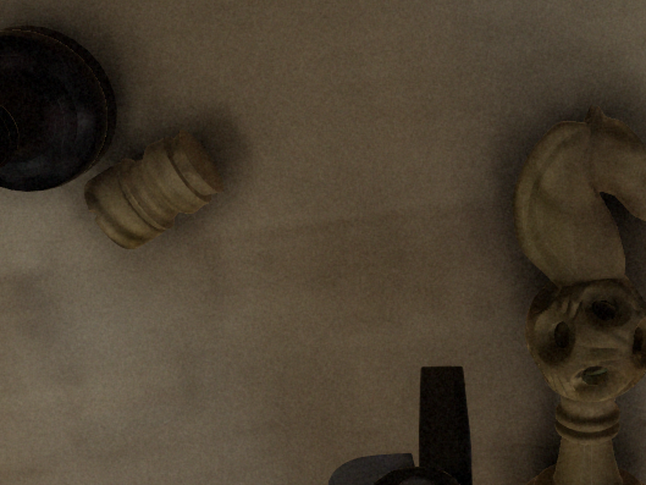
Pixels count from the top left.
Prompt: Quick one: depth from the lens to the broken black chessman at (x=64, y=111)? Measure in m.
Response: 0.183

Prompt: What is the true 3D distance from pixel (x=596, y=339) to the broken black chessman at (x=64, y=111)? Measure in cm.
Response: 10.5

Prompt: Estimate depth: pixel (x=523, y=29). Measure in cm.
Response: 18.1

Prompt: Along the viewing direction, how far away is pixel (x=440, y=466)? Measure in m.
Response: 0.127

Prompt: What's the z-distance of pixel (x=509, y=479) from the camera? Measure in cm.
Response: 21.3

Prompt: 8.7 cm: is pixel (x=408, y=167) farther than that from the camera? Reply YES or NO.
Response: YES

